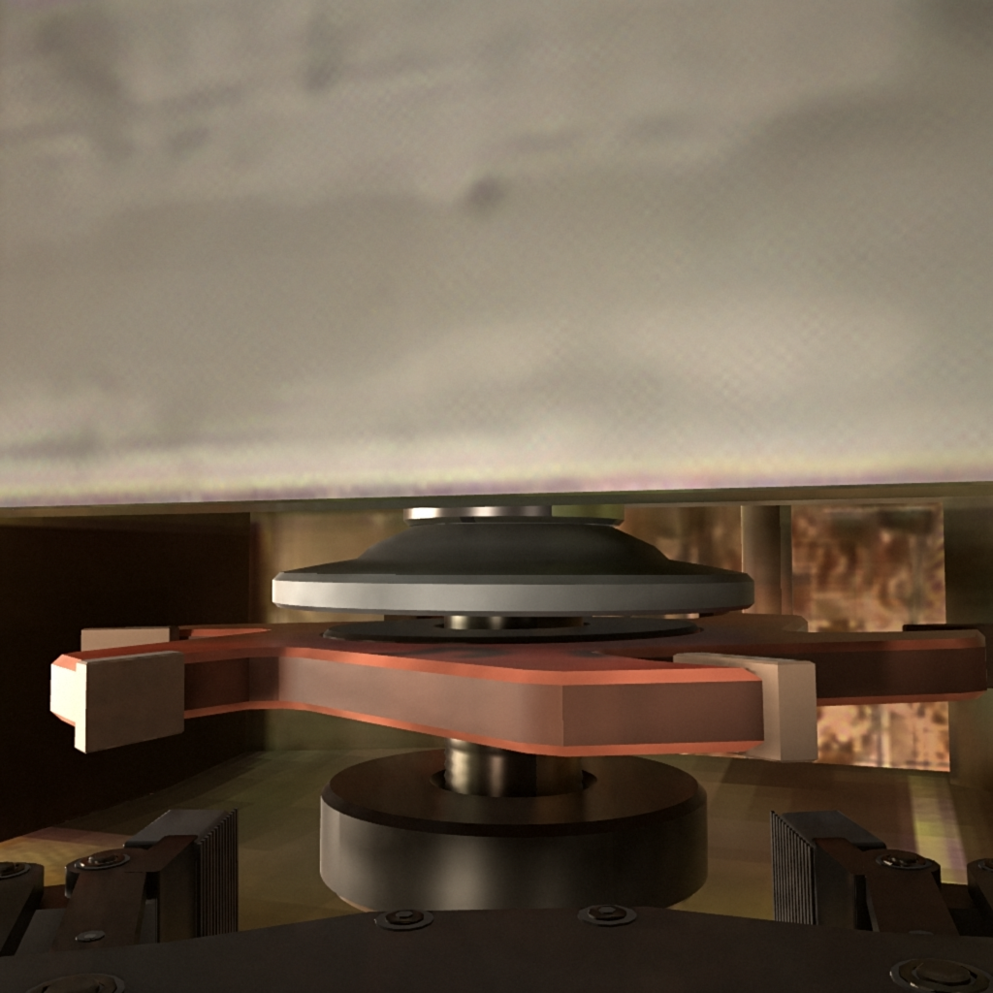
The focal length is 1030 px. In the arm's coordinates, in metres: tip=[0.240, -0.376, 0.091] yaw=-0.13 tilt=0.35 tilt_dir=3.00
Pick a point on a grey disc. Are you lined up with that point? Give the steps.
Grey disc: pixel (464, 552)
Spot straight below the gripper: (533, 842)
Gap right in the picture: about -0.013 m
Gap up in the picture: about 0.043 m
Picture right, in the arm's axes = (cos(yaw), sin(yaw)) = (cos(-0.13), sin(-0.13)) = (0.992, -0.130)
Picture up, in the arm's axes = (-sin(yaw), cos(yaw)) = (0.130, 0.992)
Move = gap right * picture right + gap up * picture up = -0.013 * (0.992, -0.130) + 0.043 * (0.130, 0.992) = (-0.007, 0.044) m
Target = tip + move = (0.240, -0.376) + (-0.007, 0.044) = (0.233, -0.332) m
Length of the move = sqrt((-0.007)^2 + 0.044^2) = 0.045 m
Lined up (within 0.02 m)? 0.045 >= 0.02, so no
